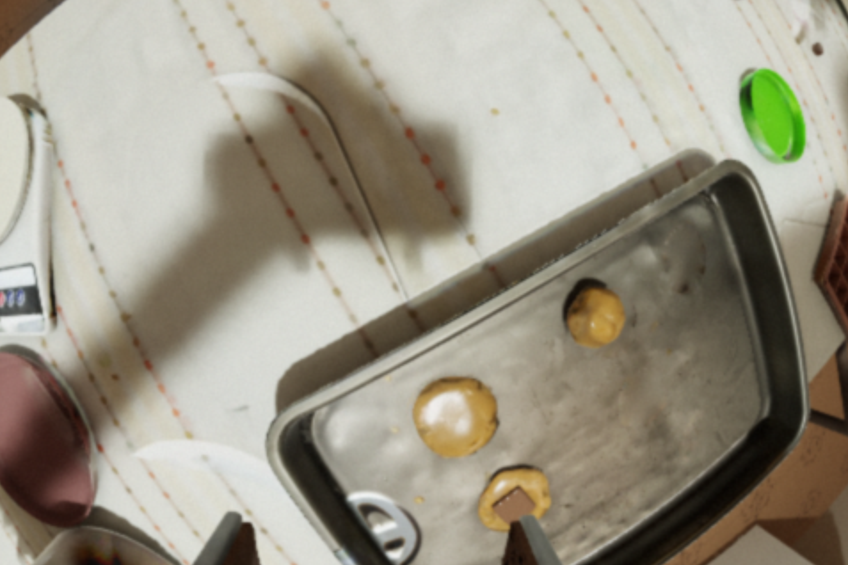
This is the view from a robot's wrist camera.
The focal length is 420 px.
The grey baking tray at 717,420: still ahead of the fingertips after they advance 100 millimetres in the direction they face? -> Yes.
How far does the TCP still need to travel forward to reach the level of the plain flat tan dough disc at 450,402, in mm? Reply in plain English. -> I'd say 195 millimetres.
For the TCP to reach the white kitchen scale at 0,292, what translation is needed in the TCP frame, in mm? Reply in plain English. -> About 350 millimetres left, 30 millimetres up and 185 millimetres forward.
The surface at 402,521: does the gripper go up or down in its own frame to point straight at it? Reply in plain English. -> In the end effector's frame, pointing straight at the surface at 402,521 requires the gripper to move down.
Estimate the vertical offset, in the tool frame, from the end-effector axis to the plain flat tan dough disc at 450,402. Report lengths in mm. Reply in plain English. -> The up/down offset of the plain flat tan dough disc at 450,402 from the tool axis, in the gripper frame, is 43 millimetres down.
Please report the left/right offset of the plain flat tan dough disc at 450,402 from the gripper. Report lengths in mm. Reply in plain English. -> 43 millimetres right or so.
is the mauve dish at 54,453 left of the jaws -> Yes.
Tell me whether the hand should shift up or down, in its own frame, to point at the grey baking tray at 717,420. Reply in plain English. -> To aim directly at the grey baking tray at 717,420, the end effector must shift, in its own frame, down.
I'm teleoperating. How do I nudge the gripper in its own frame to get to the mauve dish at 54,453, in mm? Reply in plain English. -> The fingertips will meet the mauve dish at 54,453 after a gripper-frame move of 318 millimetres left, 126 millimetres down and 187 millimetres forward.
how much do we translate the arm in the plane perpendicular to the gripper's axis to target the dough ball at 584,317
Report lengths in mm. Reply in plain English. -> 132 millimetres right and 19 millimetres up, roughly.
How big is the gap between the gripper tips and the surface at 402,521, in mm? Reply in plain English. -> It measures 244 millimetres.
